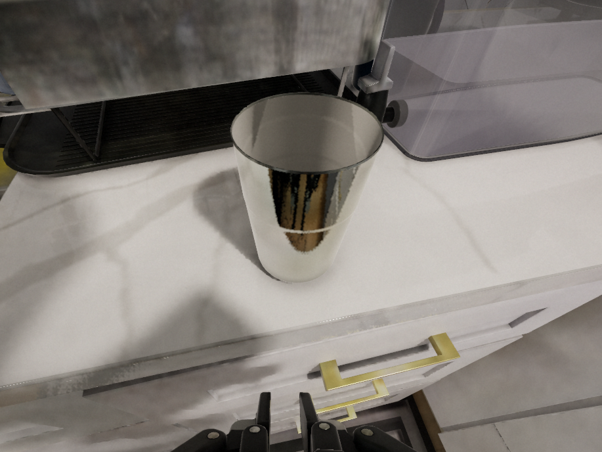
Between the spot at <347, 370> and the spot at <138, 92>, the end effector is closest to the spot at <347, 370>.
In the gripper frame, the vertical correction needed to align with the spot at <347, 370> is 2.9cm down.
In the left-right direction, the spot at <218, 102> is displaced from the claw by 7.7cm to the left.
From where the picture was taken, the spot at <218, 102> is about 33.0cm away.
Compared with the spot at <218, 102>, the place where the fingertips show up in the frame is lower.
